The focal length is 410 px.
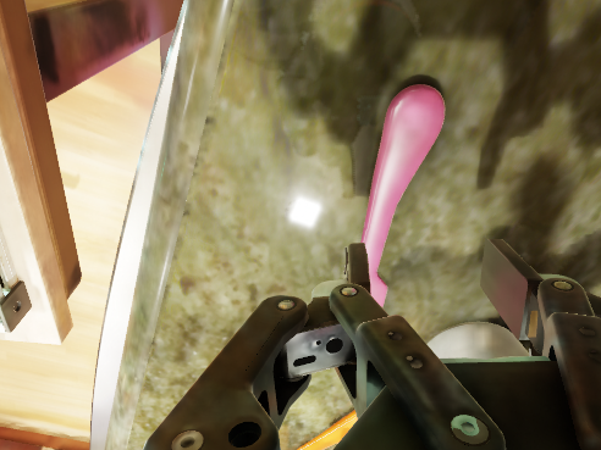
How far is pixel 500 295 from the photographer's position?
0.470 feet

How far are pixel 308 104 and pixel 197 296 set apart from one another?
0.395ft

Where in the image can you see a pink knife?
(396, 166)

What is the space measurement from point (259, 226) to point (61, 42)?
38.8 centimetres

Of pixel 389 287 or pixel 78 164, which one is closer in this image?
pixel 389 287

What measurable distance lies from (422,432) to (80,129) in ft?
4.207

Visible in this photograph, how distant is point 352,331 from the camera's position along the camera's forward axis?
103 mm

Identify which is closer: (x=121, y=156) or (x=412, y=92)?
(x=412, y=92)

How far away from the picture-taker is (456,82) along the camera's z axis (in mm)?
156

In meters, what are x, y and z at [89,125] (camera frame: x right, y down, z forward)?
(-0.554, -0.265, 1.154)

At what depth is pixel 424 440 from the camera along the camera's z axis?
70mm

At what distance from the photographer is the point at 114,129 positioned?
1.158m

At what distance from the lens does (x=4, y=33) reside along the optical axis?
1.135 ft

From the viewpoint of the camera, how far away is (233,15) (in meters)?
0.149

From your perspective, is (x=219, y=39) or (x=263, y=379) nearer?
(x=263, y=379)

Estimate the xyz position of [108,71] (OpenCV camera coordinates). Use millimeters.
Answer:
(-470, -380, 1073)

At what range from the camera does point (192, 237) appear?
204 mm

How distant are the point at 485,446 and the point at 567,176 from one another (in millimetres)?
154
